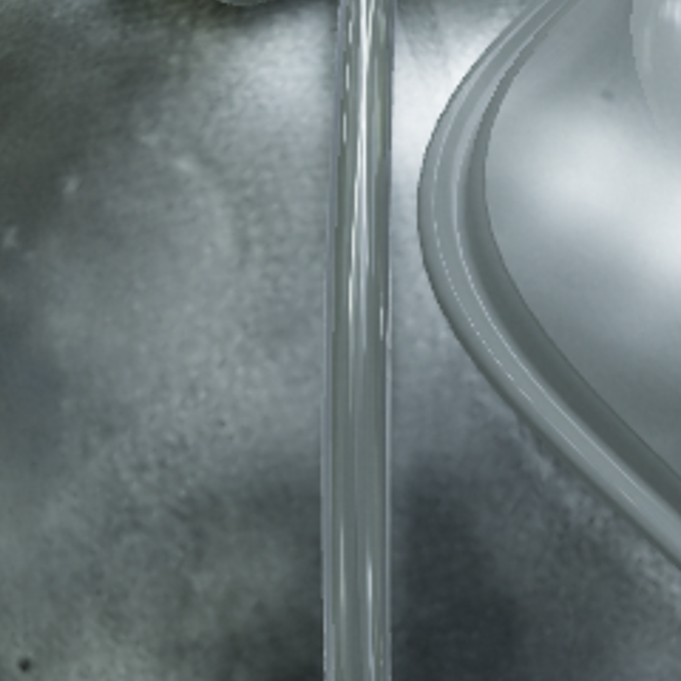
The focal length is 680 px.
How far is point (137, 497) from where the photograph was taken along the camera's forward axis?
4.35 inches

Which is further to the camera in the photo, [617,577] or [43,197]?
[43,197]

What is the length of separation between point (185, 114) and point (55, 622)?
0.096 meters

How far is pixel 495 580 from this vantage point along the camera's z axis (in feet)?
0.336

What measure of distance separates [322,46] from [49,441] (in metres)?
0.088

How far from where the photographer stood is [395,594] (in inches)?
4.08

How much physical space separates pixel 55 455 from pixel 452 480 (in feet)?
0.230

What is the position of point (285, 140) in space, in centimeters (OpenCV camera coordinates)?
(-1.1, -3.7, 12.1)

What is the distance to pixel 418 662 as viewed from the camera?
101mm

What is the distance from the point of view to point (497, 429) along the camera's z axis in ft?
0.351

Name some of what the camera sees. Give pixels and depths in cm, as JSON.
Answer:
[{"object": "clear straw", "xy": [373, 18], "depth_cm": 11.3}]

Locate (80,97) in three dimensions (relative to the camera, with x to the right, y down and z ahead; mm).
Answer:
(-53, -51, 128)

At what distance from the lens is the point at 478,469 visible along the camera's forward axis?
4.17 inches

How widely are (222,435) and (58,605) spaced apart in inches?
1.74

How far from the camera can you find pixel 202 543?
4.25 inches

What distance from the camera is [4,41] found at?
0.442ft

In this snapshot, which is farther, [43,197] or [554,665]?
[43,197]
